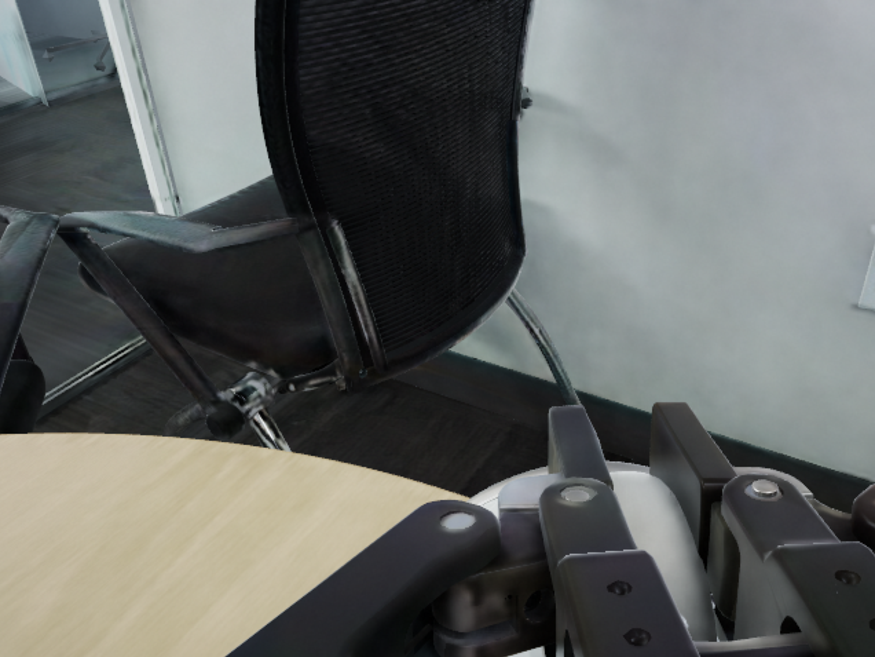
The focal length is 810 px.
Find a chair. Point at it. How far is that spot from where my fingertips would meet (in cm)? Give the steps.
Where the fingertips would meet: at (617, 448), depth ≈ 17.1 cm
Chair: at (339, 269), depth ≈ 84.5 cm
Forward = object depth − fingertip depth = 84.5 − 17.1 = 67.4 cm
Right of the fingertips ≈ -19.6 cm
Down from the fingertips ≈ -8.9 cm
Straight-line distance = √(forward² + right² + down²) = √(67.4² + (-19.6)² + (-8.9)²) = 70.8 cm
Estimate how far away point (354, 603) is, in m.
0.099
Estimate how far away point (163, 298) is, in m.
0.949
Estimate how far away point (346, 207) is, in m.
0.819
